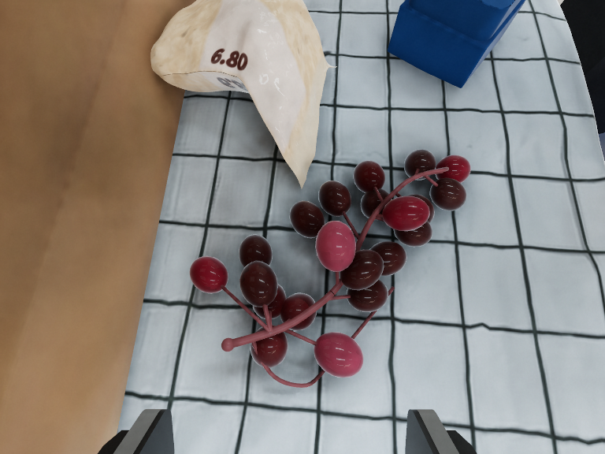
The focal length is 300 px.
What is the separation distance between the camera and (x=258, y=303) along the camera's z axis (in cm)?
13.9

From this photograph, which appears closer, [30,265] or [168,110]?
[30,265]

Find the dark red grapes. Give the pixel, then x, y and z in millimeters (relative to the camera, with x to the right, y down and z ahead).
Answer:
(256,248), at (-24, 11, 156)

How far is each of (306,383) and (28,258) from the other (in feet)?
0.422

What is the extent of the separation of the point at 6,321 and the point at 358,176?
0.163m

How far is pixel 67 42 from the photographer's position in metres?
0.124

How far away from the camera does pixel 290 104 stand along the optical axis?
0.174m

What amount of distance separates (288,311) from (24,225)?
109 millimetres

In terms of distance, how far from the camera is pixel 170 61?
18.1cm

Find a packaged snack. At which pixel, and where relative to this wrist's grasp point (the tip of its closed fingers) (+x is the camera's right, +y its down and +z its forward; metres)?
(291, 52), offset (-0.003, -0.167, 0.080)

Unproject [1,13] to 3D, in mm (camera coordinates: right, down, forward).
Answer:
(-96, -68, 96)

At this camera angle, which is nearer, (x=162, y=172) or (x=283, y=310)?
(x=283, y=310)

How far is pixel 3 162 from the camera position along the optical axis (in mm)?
100

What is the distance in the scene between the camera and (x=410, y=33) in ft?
0.672

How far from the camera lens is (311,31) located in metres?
0.191

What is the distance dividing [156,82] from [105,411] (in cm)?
18.4

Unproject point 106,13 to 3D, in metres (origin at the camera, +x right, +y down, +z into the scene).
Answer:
(-0.097, -0.106, 0.149)

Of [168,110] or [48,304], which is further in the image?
[168,110]

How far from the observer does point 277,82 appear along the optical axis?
0.563 ft
